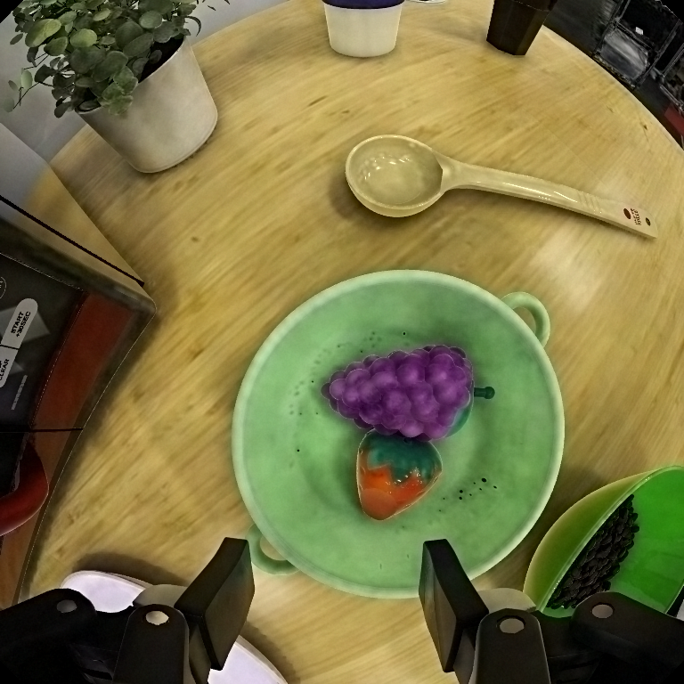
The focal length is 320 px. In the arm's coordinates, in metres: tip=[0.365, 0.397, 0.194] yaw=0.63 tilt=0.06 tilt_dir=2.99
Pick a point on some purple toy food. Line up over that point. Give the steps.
Purple toy food: pixel (361, 392)
Spot straight below the gripper: (345, 483)
Error right in the picture ~ 0.008 m
Error up in the picture ~ 0.056 m
Picture right, in the arm's axes = (cos(yaw), sin(yaw)) = (cos(0.63), sin(0.63)) = (0.808, 0.589)
Picture up, in the arm's axes = (-sin(yaw), cos(yaw)) = (-0.589, 0.808)
Move = error right * picture right + error up * picture up = 0.008 * (0.808, 0.589) + 0.056 * (-0.589, 0.808) = (-0.027, 0.050) m
Goal = tip + move = (0.365, 0.397) + (-0.027, 0.050) = (0.338, 0.447) m
Distance to move = sqrt((-0.027)**2 + 0.050**2) = 0.057 m
Lined up already (within 0.02 m)? 0.057 >= 0.02, so no
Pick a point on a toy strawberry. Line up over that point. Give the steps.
Toy strawberry: pixel (398, 474)
Spot straight below the gripper: (345, 483)
Error right in the picture ~ 0.024 m
Error up in the picture ~ 0.018 m
Picture right, in the arm's axes = (cos(yaw), sin(yaw)) = (cos(0.63), sin(0.63)) = (0.808, 0.589)
Picture up, in the arm's axes = (-sin(yaw), cos(yaw)) = (-0.589, 0.808)
Move = error right * picture right + error up * picture up = 0.024 * (0.808, 0.589) + 0.018 * (-0.589, 0.808) = (0.009, 0.029) m
Goal = tip + move = (0.365, 0.397) + (0.009, 0.029) = (0.374, 0.426) m
Distance to move = sqrt(0.009**2 + 0.029**2) = 0.030 m
Lined up already (within 0.02 m)? 0.030 >= 0.02, so no
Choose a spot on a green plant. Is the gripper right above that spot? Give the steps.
Green plant: pixel (173, 103)
Spot straight below the gripper: (345, 483)
Error right in the picture ~ -0.120 m
Error up in the picture ~ 0.248 m
Picture right, in the arm's axes = (cos(yaw), sin(yaw)) = (cos(0.63), sin(0.63)) = (0.808, 0.589)
Picture up, in the arm's axes = (-sin(yaw), cos(yaw)) = (-0.589, 0.808)
Move = error right * picture right + error up * picture up = -0.120 * (0.808, 0.589) + 0.248 * (-0.589, 0.808) = (-0.243, 0.130) m
Goal = tip + move = (0.365, 0.397) + (-0.243, 0.130) = (0.122, 0.527) m
Distance to move = sqrt((-0.243)**2 + 0.130**2) = 0.276 m
Lined up (within 0.02 m)? 0.276 >= 0.02, so no
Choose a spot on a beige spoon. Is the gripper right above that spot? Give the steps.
Beige spoon: pixel (389, 169)
Spot straight below the gripper: (345, 483)
Error right in the picture ~ 0.031 m
Error up in the picture ~ 0.205 m
Picture right, in the arm's axes = (cos(yaw), sin(yaw)) = (cos(0.63), sin(0.63)) = (0.808, 0.589)
Picture up, in the arm's axes = (-sin(yaw), cos(yaw)) = (-0.589, 0.808)
Move = error right * picture right + error up * picture up = 0.031 * (0.808, 0.589) + 0.205 * (-0.589, 0.808) = (-0.096, 0.184) m
Goal = tip + move = (0.365, 0.397) + (-0.096, 0.184) = (0.269, 0.581) m
Distance to move = sqrt((-0.096)**2 + 0.184**2) = 0.208 m
Lined up (within 0.02 m)? 0.208 >= 0.02, so no
